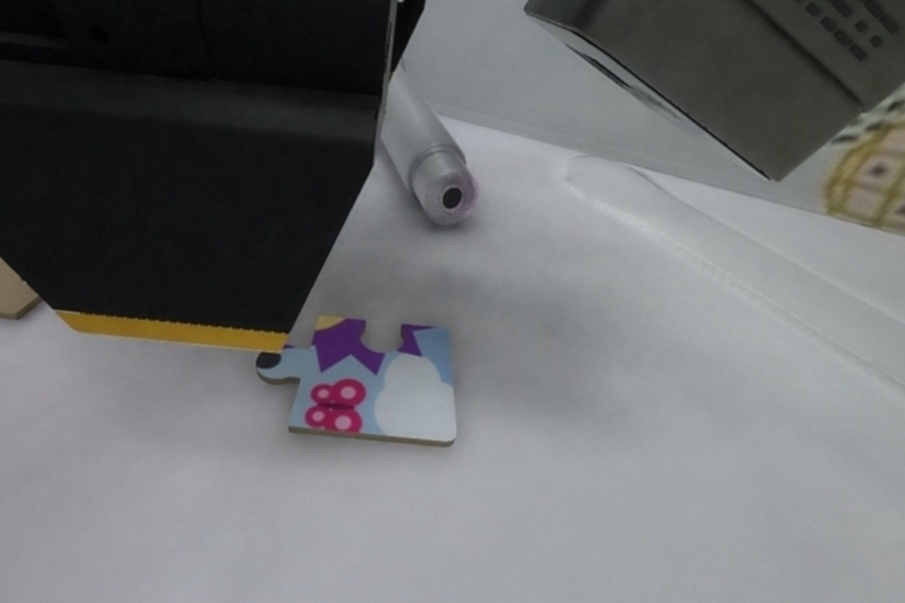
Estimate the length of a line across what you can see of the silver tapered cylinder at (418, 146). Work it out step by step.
Real size ≈ 3.1 cm
Edges: (394, 162), (446, 129)
Apparent size = √((446 - 394)² + (162 - 129)²) = 62 px
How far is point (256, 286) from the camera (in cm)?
6.1
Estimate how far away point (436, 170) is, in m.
0.189
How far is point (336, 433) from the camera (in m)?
0.108
